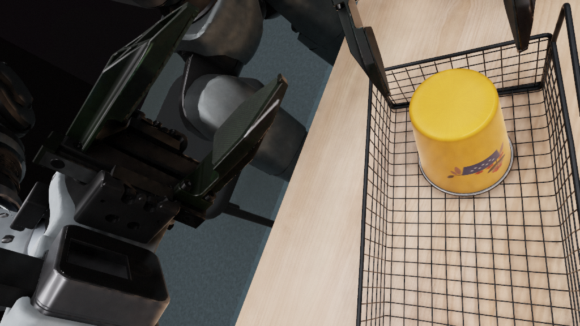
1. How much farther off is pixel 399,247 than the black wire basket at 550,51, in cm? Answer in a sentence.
The depth of pixel 399,247 exceeds that of the black wire basket at 550,51 by 7.8 cm.
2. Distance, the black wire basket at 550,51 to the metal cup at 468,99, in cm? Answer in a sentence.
In the real scene, the black wire basket at 550,51 and the metal cup at 468,99 are separated by 9.4 cm, point to point.
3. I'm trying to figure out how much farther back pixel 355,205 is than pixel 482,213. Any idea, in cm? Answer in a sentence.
Pixel 355,205 is farther from the camera than pixel 482,213 by 6.5 cm.
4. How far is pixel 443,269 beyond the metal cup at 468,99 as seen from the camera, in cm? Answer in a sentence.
The distance from the camera to pixel 443,269 exceeds that to the metal cup at 468,99 by 7.8 cm.
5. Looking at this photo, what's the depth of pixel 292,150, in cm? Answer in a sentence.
Relative to the camera, pixel 292,150 sits at a depth of 48.2 cm.
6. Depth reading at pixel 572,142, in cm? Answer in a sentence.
The estimated depth of pixel 572,142 from the camera is 23.5 cm.
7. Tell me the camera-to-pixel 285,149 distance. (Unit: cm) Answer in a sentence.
Seen from the camera, pixel 285,149 lies at a depth of 47.7 cm.
